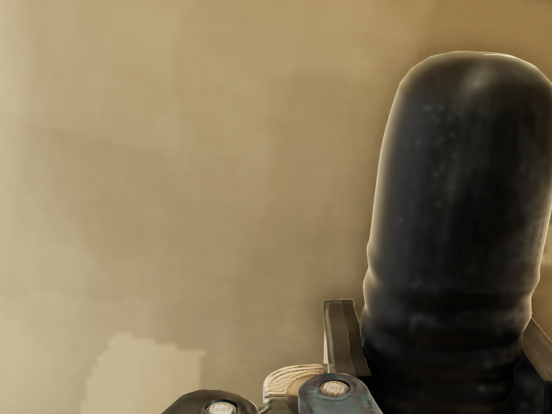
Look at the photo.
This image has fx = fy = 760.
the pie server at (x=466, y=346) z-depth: 136 mm.
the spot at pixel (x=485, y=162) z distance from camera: 122 mm.
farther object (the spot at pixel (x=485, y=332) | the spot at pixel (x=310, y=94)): The spot at pixel (x=310, y=94).
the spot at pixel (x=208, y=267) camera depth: 188 mm.
